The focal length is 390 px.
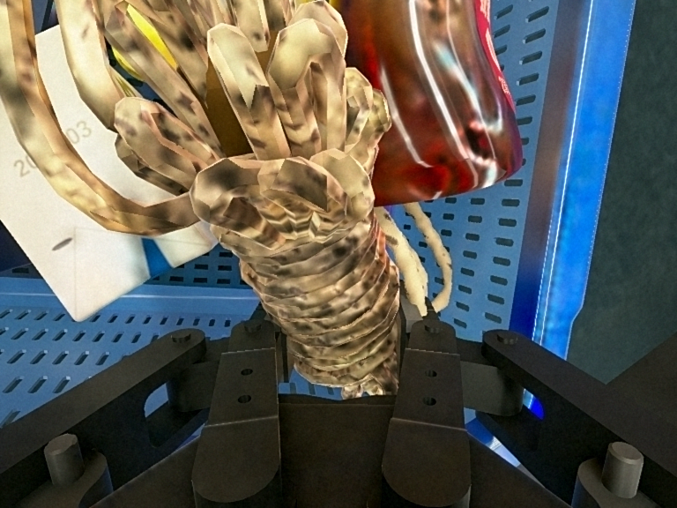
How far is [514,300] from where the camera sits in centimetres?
14.2

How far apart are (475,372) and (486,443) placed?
0.172 ft

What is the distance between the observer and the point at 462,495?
0.164 feet

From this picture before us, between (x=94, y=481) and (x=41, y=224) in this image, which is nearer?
(x=94, y=481)

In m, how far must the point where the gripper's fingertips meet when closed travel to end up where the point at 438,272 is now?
0.06

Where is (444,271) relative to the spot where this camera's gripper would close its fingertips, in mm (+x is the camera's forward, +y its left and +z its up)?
(22, -44, 14)

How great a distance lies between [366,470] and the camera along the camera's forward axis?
0.06m

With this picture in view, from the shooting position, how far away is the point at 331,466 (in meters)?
0.07

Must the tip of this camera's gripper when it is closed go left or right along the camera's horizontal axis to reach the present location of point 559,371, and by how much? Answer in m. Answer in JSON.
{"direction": "right", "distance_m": 0.047}

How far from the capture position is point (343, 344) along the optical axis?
4.45 inches

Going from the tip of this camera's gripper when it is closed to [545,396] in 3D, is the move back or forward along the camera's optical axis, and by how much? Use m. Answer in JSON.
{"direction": "back", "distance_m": 0.066}

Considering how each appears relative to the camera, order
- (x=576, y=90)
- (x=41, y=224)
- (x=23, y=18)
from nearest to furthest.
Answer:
(x=23, y=18) < (x=41, y=224) < (x=576, y=90)

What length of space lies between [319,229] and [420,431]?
0.04m

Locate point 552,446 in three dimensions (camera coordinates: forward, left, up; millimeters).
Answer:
(84, -46, -41)

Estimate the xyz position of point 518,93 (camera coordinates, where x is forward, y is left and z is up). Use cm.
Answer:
(14.4, -6.6, 5.9)

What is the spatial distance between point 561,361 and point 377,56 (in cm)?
8.8

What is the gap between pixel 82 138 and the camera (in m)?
0.10

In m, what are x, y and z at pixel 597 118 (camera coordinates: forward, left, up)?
(0.128, -0.084, 0.044)

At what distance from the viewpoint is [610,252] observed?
260 millimetres

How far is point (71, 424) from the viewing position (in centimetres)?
7.4

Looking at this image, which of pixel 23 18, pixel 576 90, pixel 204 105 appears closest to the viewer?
pixel 23 18

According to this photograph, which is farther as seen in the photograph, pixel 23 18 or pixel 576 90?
pixel 576 90

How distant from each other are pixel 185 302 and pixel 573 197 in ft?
0.60

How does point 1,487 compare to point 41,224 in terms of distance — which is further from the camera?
point 41,224

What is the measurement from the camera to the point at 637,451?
0.216 feet

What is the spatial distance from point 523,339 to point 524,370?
0.01m

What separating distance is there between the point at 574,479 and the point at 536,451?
12mm
